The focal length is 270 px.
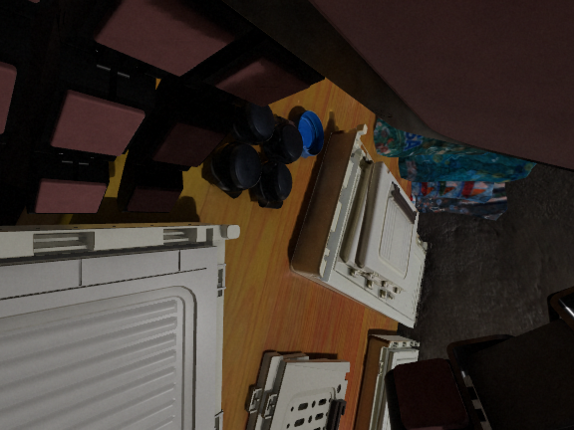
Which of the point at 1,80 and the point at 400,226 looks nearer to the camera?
the point at 1,80

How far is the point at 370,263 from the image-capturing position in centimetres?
36.4

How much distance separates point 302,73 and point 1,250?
0.154m

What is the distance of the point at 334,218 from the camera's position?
0.342 m

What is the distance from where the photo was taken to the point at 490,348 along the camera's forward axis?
0.094 metres

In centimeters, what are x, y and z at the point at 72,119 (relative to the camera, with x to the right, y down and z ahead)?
(-7.4, -3.3, 9.8)

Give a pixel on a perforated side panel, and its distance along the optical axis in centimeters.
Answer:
(268, 371), 30.9 centimeters

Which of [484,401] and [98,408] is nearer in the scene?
[484,401]

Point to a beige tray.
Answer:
[326, 191]

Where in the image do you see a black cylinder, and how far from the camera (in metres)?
[274,181], 0.279 metres

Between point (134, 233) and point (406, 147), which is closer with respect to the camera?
point (134, 233)

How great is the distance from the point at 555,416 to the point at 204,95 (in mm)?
158

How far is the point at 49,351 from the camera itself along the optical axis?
15.8cm

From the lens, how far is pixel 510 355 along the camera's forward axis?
0.287ft

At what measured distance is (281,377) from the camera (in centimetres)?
31.3

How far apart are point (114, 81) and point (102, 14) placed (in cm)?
3.7

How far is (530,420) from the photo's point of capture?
2.90 inches

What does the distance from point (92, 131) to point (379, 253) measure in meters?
0.362

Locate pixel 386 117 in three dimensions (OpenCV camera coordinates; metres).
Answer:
(0.027, -0.026, 0.071)

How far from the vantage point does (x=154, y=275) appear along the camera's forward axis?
191mm
